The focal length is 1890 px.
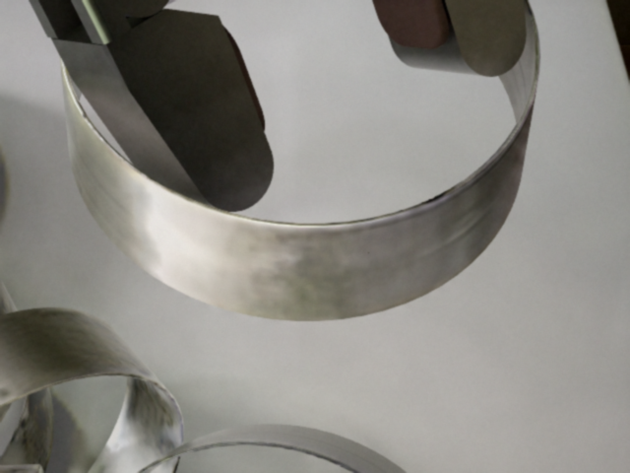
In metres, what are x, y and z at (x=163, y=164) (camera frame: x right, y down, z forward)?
(-0.036, -0.017, 0.448)

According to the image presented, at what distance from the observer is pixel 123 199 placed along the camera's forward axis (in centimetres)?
45.5

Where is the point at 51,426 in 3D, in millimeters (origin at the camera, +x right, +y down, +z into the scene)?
(-87, 63, 624)

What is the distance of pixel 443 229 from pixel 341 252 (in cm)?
2.7

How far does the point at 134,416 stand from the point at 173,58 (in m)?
0.197

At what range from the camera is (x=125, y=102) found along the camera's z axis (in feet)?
1.434

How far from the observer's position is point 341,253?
44.1 cm

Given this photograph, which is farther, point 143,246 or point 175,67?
point 143,246

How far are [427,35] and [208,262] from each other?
3.27 inches

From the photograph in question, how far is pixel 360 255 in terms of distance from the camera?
443 millimetres

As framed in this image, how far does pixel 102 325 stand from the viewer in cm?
56.3

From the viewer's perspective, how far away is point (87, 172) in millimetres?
468

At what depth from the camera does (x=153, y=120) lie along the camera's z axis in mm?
433

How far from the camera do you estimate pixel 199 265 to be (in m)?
0.452

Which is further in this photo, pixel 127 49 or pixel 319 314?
pixel 319 314

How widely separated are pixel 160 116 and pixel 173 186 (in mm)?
26

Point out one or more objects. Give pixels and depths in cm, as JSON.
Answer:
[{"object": "silver ring mold", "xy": [437, 231], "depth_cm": 44.9}]
